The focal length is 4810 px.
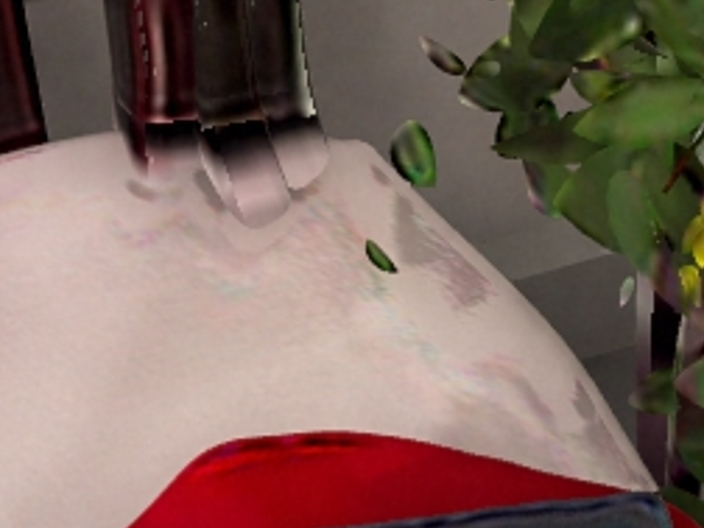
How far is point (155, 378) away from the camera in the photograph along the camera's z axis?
2623 millimetres

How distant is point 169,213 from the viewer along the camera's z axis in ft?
8.927

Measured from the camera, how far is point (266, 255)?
105.78 inches

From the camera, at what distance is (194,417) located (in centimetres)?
259.6

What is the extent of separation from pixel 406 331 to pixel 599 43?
28.1 cm

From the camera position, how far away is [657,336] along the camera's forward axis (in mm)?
2720

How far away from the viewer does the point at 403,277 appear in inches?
104.55

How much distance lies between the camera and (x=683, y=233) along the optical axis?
95.02 inches

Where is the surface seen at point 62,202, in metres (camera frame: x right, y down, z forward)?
(-0.164, -0.035, 2.737)

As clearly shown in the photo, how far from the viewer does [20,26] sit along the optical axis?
2.757m

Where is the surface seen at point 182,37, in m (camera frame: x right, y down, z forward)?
(-0.097, -0.129, 2.751)

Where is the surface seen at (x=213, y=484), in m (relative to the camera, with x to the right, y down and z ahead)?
(-0.070, 0.111, 2.428)

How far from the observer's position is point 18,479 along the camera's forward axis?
8.473 ft
